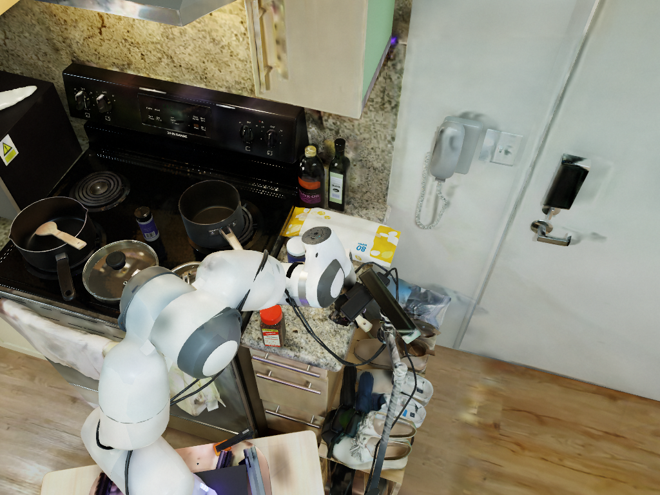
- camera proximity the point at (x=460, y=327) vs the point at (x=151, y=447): The point at (x=151, y=447)
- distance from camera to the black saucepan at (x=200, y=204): 1.65m
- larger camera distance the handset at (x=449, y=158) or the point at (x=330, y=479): The point at (x=330, y=479)
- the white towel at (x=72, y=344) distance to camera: 1.49m
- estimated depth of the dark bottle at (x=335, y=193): 1.70m
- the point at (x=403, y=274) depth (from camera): 2.08m
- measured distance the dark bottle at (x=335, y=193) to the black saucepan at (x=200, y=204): 0.42m
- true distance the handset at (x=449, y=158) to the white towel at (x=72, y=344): 1.16m
